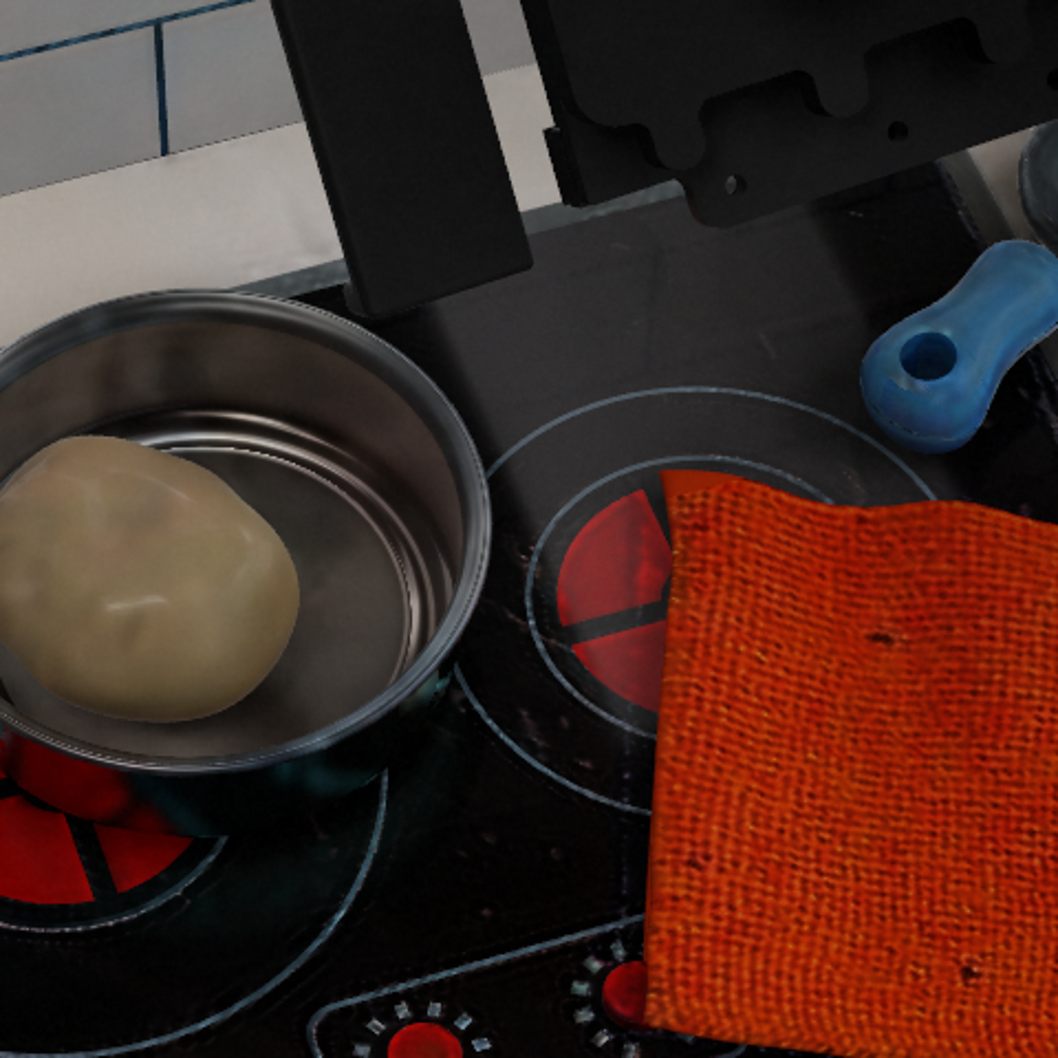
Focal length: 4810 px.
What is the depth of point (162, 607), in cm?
76.8
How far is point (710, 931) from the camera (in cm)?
76.6
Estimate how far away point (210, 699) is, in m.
0.780
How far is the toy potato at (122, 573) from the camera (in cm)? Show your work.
Actual span: about 5.2 cm
Edge pixels: (15, 473), (249, 692)
Span in the image = sqrt((249 - 15)^2 + (692 - 473)^2) = 320 px
Depth = focal length * actual span / span in the image = 4810 * 5.2 / 320 = 78.2 cm
